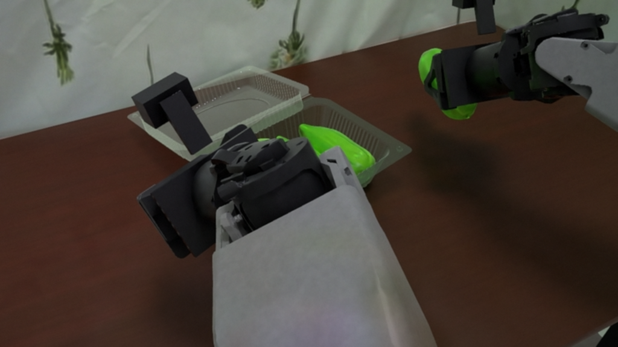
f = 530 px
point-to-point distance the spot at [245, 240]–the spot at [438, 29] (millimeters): 837
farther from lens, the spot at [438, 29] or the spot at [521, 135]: spot at [438, 29]
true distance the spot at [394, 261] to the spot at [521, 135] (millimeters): 559
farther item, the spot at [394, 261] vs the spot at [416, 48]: spot at [416, 48]
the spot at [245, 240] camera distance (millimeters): 289
